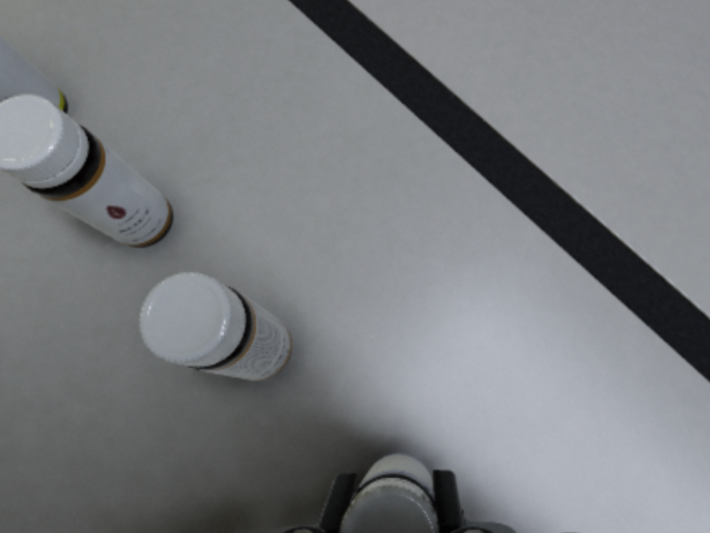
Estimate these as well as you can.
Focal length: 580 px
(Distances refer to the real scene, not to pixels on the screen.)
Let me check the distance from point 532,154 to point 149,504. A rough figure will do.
19 cm
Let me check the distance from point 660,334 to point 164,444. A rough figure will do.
19 cm
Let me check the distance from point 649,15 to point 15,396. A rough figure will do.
30 cm
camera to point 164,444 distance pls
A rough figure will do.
22 cm
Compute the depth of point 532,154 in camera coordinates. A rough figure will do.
23 cm
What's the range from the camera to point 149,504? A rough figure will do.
22 cm
